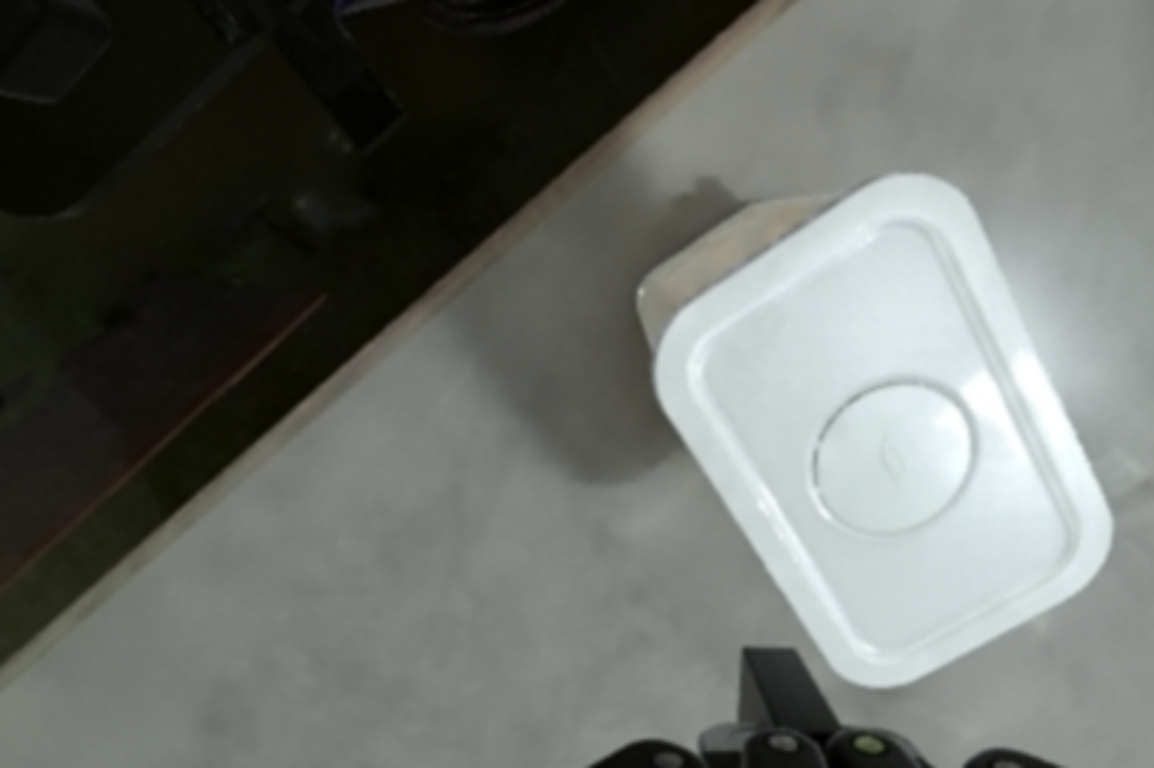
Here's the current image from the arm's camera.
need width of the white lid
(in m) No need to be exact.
0.11 m
